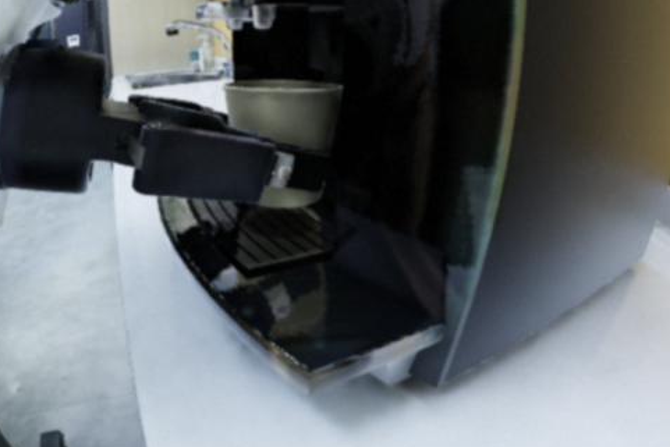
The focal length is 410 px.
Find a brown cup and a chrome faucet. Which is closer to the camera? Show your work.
Brown cup: at (301, 121), depth ~ 20.0 cm
Chrome faucet: at (172, 29), depth ~ 138.4 cm
Comparison: 20.0 < 138.4
Closer: brown cup
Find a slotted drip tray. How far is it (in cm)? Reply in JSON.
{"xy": [240, 237], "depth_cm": 21.9}
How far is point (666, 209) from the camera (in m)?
0.35
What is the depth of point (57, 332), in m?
1.46
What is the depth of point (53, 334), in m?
1.44
